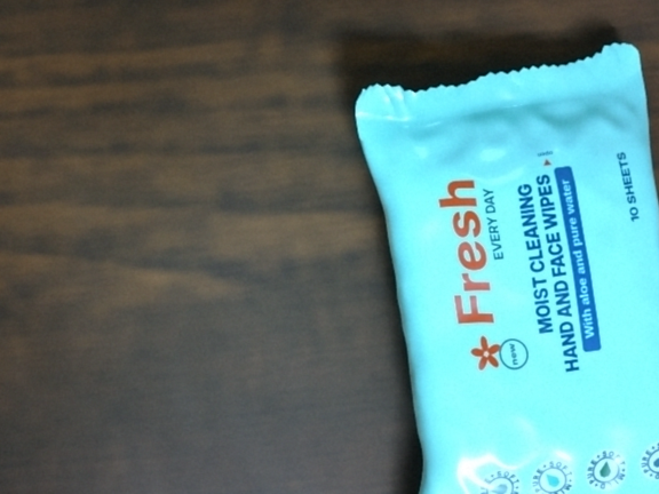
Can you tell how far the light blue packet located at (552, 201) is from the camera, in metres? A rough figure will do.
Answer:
around 0.25 m
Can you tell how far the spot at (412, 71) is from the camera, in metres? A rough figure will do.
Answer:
around 0.28 m
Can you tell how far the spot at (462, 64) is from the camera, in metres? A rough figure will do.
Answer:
around 0.28 m
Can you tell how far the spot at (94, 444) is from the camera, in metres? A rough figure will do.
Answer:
around 0.27 m
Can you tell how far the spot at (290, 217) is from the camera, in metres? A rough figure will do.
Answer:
around 0.28 m
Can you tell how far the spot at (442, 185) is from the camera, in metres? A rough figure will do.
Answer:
around 0.25 m
